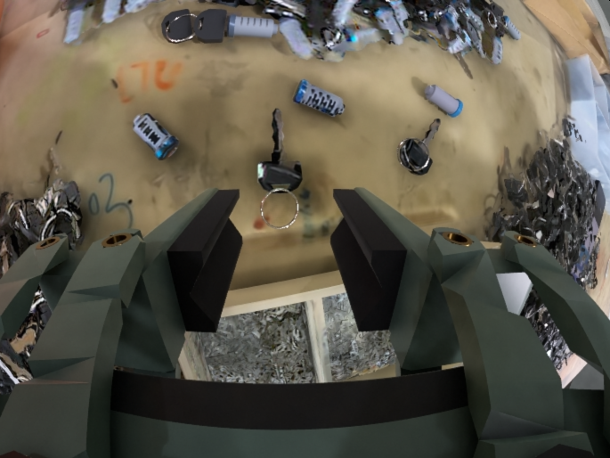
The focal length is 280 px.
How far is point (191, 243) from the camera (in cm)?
5.6
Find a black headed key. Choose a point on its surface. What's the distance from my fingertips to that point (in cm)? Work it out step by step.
Where the fingertips would meet: pixel (286, 217), depth ~ 10.1 cm
Black headed key: pixel (286, 171), depth ~ 16.5 cm
Ahead = object depth - fingertip depth = 16.5 - 10.1 = 6.4 cm
Right of the fingertips ~ -0.1 cm
Down from the fingertips ~ -3.7 cm
Distance = sqrt(ahead**2 + right**2 + down**2) = sqrt(6.4**2 + (-0.1)**2 + (-3.7)**2) = 7.4 cm
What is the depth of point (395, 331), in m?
0.058
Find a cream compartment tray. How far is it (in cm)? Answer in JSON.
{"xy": [313, 298], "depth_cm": 15.0}
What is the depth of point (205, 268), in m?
0.069
